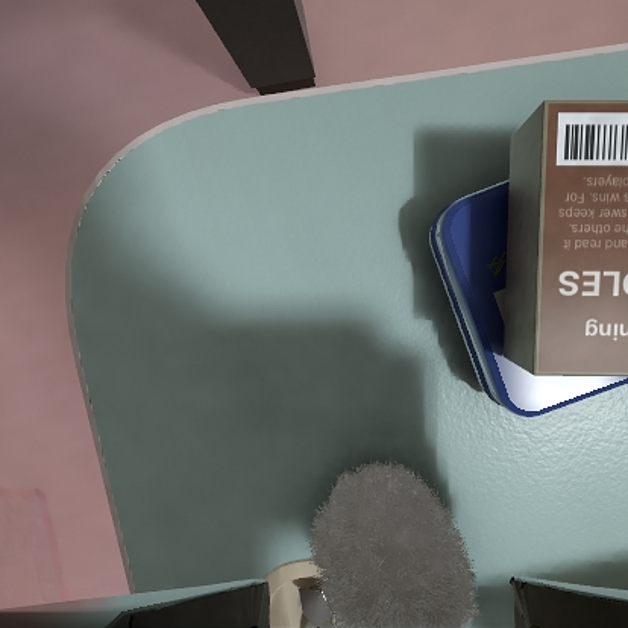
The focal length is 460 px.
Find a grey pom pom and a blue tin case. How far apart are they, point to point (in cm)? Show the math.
Grey pom pom: at (392, 539), depth ≈ 11.5 cm
Blue tin case: at (460, 316), depth ≈ 13.3 cm
Offset across the image ≈ 6.0 cm
Depth offset = 13.3 - 11.5 = 1.8 cm
Total distance = sqrt(offset across the image^2 + depth offset^2) = sqrt(6.0^2 + 1.8^2) = 6.3 cm
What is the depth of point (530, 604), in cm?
10.3
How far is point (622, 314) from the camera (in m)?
0.095
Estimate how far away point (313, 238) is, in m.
0.144
